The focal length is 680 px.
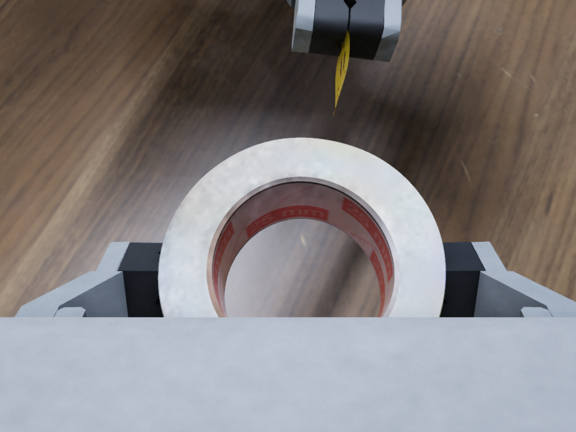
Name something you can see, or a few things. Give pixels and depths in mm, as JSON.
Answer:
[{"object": "white roll", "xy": [294, 164], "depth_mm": 166}, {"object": "yellow smiley sticker", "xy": [340, 81], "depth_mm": 197}]

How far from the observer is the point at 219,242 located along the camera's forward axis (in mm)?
164

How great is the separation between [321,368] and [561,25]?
360mm

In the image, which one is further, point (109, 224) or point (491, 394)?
point (109, 224)

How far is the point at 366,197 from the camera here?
16.4 centimetres

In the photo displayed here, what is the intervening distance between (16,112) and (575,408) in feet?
1.07

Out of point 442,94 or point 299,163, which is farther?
point 442,94

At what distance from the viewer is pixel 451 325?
0.401 ft

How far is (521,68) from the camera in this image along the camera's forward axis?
0.39m

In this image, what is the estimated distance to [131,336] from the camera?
0.12m

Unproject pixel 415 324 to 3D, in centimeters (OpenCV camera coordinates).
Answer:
(2.3, 2.0, 12.2)

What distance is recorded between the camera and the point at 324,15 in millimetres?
189

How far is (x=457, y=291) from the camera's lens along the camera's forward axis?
0.525 feet

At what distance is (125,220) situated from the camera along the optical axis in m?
0.34

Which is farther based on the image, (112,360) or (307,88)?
(307,88)

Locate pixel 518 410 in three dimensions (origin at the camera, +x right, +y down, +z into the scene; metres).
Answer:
(0.035, 0.029, 0.102)

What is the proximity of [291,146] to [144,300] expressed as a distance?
0.05 meters
